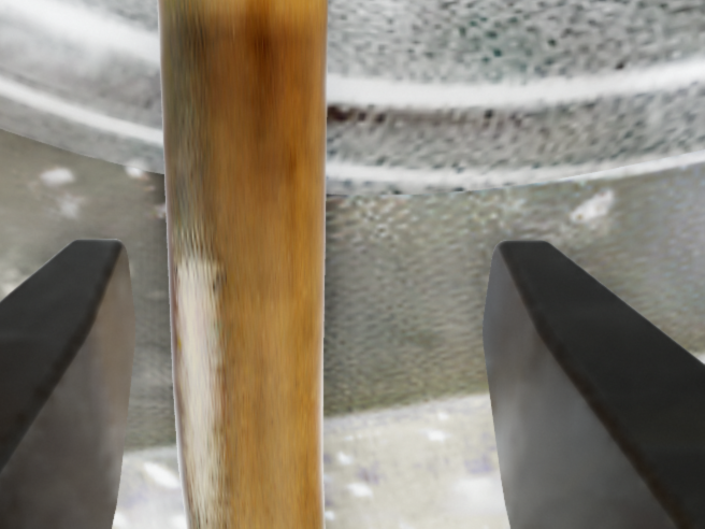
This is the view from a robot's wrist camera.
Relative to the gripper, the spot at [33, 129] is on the left.
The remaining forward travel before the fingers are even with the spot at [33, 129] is 1.4 centimetres.
